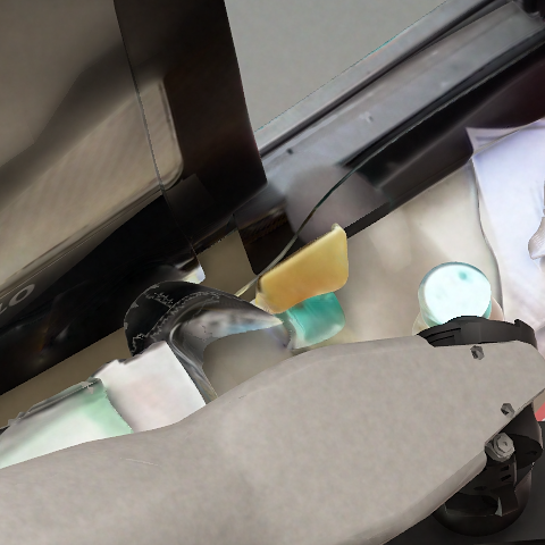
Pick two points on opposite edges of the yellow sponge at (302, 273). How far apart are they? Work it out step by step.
True size ≈ 3.1 cm
Edges: (290, 255), (318, 295)
Size in pixels = √((318 − 290)² + (295 − 255)²) = 49 px
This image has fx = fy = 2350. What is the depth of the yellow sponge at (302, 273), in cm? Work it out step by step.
Distance = focal length × true size ÷ size in pixels = 2350 × 3.1 ÷ 49 = 148.7 cm
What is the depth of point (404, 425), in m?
1.046
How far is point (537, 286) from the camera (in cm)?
148.0
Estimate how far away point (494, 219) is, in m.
1.506
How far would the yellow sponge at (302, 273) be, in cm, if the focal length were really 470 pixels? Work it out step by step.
Distance = focal length × true size ÷ size in pixels = 470 × 3.1 ÷ 49 = 29.7 cm
